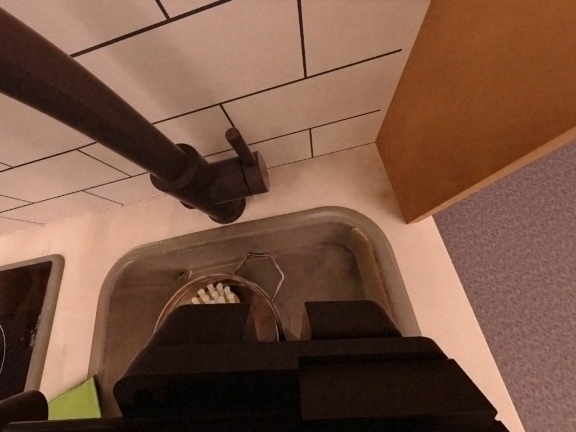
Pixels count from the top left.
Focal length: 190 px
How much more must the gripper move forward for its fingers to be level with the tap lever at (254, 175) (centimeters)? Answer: 1.4 cm
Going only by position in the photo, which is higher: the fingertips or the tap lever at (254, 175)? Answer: the tap lever at (254, 175)
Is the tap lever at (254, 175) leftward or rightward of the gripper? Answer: left
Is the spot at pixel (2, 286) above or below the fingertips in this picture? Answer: above
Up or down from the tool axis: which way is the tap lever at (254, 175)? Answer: up
